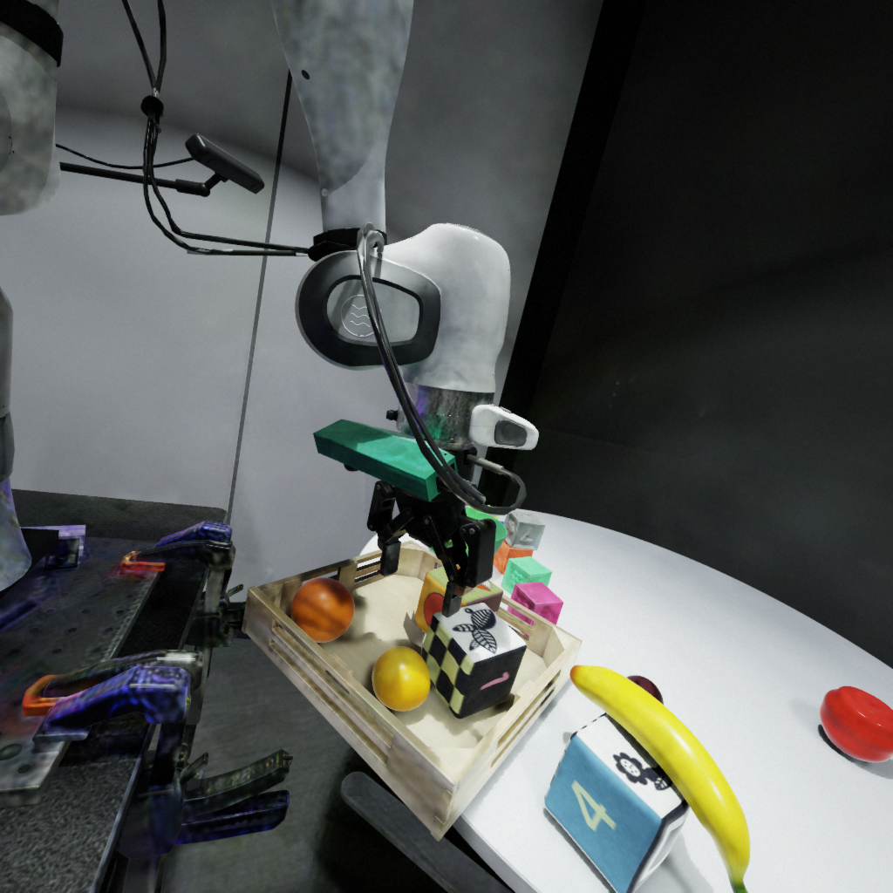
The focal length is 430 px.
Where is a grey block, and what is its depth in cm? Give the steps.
Pixel: (526, 534)
Edge pixels: (521, 548), (526, 511)
Apparent span = √((526 − 521)² + (548 − 511)²) = 37 px
Real span ≈ 7.1 cm
Depth = focal length × real span / apparent span = 430 × 7.1 / 37 = 82.5 cm
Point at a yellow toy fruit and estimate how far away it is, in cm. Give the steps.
Pixel: (391, 675)
Edge pixels: (372, 678), (429, 678)
Apparent span = 429 − 372 = 57 px
Real span ≈ 5.7 cm
Depth = focal length × real span / apparent span = 430 × 5.7 / 57 = 43.0 cm
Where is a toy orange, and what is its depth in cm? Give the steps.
Pixel: (325, 597)
Edge pixels: (300, 586), (347, 629)
Apparent span = √((347 − 300)² + (629 − 586)²) = 64 px
Real span ≈ 7.3 cm
Depth = focal length × real span / apparent span = 430 × 7.3 / 64 = 49.0 cm
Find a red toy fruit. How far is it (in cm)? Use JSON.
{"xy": [869, 726], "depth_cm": 50.9}
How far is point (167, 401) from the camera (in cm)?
128.3
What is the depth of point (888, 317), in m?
0.92
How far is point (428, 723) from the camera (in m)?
0.43
